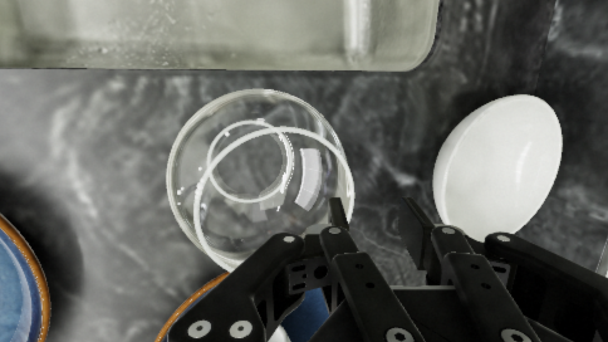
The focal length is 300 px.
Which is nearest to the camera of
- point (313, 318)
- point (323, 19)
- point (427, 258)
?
point (427, 258)

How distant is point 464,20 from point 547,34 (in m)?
0.11

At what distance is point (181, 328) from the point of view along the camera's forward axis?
0.247 ft

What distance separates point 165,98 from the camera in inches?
8.55

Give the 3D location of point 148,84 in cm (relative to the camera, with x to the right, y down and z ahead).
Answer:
(-10.6, -5.9, 21.1)

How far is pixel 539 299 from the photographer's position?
108mm

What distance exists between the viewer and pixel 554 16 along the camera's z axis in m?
0.31

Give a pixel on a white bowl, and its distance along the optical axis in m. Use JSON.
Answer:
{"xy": [503, 162], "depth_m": 0.326}

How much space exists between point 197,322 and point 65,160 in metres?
0.19

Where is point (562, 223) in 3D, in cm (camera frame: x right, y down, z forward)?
(27.4, 5.5, 31.7)

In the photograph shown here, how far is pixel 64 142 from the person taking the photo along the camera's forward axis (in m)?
0.20

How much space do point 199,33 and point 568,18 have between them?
1.227 ft

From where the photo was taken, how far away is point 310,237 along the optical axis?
12.8 centimetres

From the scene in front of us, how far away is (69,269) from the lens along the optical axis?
0.752 feet

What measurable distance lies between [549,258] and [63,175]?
0.890 ft

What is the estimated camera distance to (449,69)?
287mm

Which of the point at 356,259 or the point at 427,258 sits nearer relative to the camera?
the point at 356,259

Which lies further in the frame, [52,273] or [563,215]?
[563,215]
